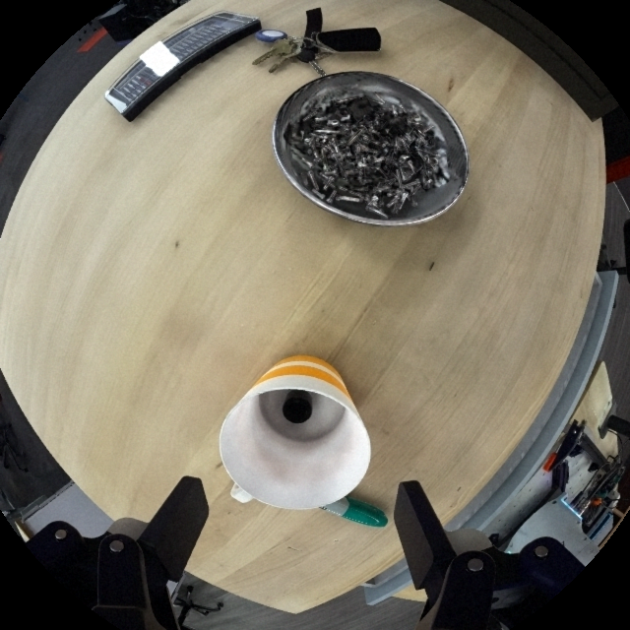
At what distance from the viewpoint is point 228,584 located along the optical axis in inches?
7.94

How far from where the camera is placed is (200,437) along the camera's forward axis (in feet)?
0.62

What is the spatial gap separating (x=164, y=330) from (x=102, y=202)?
16.2 centimetres

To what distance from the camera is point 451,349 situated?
186mm

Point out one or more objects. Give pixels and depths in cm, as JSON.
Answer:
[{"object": "black curved slab", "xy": [138, 90], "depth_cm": 15.5}]

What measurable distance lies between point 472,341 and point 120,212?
0.34 m

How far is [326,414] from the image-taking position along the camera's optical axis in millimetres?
176

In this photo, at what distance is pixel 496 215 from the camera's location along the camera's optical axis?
0.592 feet

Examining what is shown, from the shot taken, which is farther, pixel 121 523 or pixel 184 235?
pixel 184 235

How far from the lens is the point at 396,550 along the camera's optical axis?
0.20 m

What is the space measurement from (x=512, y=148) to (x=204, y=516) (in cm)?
38.1

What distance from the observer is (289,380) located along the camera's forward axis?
0.373ft

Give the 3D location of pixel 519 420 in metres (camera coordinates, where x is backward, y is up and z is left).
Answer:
(-0.188, -0.109, -0.211)

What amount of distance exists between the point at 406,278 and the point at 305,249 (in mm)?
79

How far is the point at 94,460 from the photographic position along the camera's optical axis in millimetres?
195

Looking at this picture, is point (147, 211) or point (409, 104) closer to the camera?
point (409, 104)

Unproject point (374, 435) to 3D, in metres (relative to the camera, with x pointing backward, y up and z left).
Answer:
(-0.189, -0.099, -0.049)

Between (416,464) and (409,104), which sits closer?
(409,104)
